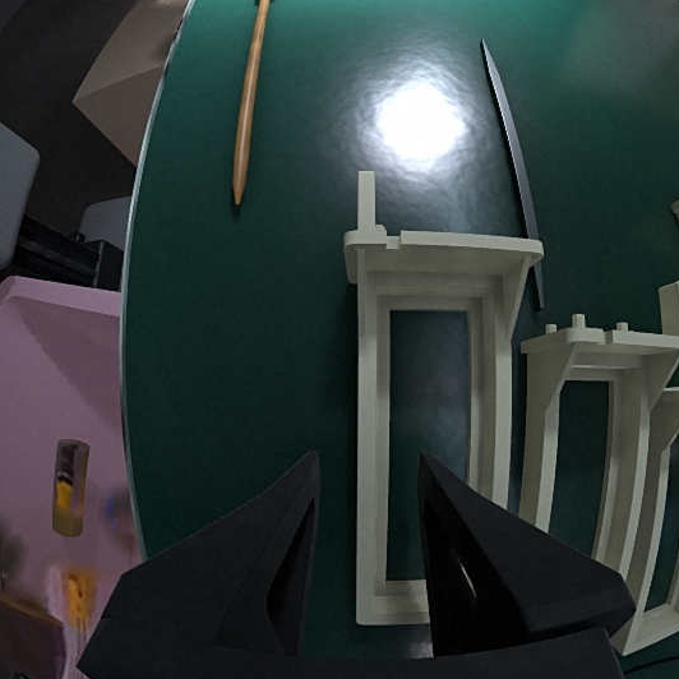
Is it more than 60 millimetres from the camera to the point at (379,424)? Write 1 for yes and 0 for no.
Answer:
1
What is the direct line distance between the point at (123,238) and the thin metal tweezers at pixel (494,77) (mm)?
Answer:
831 millimetres
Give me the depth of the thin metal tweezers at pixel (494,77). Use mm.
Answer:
144 millimetres
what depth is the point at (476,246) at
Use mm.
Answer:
98 millimetres
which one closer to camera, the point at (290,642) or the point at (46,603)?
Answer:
the point at (290,642)
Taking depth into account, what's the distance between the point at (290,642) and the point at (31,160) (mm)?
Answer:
552 millimetres
